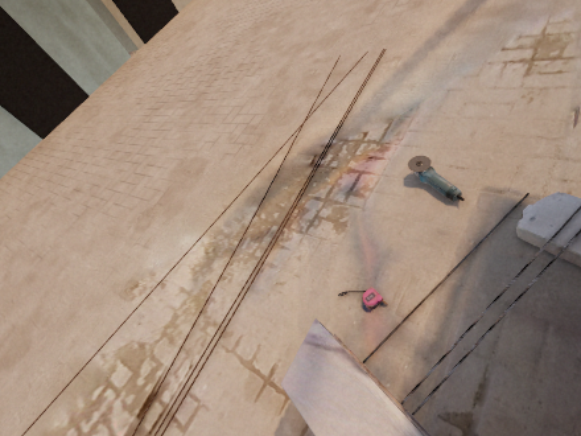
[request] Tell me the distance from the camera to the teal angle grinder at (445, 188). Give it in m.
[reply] 1.339 m
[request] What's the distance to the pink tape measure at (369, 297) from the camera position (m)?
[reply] 1.213 m
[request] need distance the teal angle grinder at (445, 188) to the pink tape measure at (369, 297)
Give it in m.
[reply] 0.564 m
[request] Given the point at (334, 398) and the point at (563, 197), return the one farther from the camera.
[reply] The point at (563, 197)
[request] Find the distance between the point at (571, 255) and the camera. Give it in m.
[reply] 1.018 m
